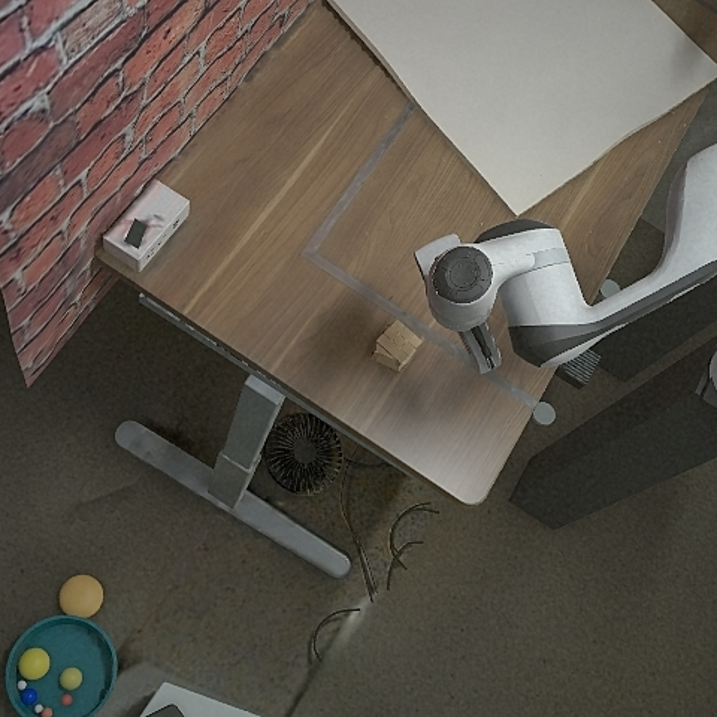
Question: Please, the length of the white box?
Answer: 0.15 metres

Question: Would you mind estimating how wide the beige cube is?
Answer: 0.06 metres

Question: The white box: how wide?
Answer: 0.08 metres

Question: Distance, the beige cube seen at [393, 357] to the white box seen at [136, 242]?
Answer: 0.45 metres

